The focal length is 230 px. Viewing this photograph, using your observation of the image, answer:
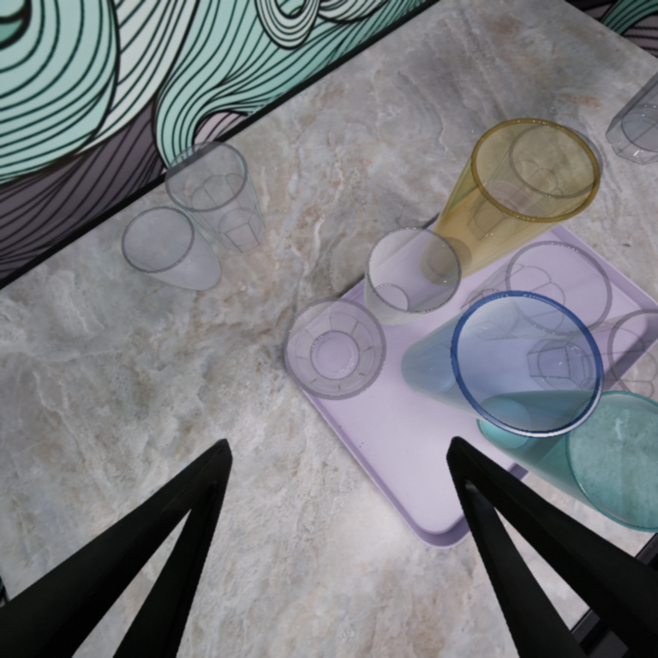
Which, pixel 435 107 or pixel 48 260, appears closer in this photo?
pixel 48 260

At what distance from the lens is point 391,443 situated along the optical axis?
251mm

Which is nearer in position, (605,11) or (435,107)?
(435,107)

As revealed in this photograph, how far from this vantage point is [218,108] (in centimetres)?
34.7

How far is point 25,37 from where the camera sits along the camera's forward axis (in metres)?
0.215

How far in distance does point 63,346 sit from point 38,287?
0.097m

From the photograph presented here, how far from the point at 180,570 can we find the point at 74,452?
32.1 cm

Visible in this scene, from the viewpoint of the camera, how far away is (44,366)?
285 millimetres

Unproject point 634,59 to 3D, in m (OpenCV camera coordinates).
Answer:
(0.473, -0.417, 0.352)

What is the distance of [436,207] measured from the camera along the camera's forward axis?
0.312 metres

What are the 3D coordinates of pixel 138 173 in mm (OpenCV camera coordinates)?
(-287, -234, 343)

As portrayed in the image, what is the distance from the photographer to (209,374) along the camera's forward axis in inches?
10.89

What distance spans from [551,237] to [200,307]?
46.2 centimetres

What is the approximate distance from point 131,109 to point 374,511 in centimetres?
56.6

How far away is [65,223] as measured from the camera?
0.332 meters

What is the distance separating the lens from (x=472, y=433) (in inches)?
9.86

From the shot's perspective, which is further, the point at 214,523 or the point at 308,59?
the point at 308,59

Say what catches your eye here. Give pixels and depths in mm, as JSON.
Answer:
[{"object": "blue glass", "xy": [540, 379], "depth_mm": 159}, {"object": "tall clear glass", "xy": [212, 201], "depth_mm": 285}, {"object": "yellow glass", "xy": [501, 181], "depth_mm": 205}]
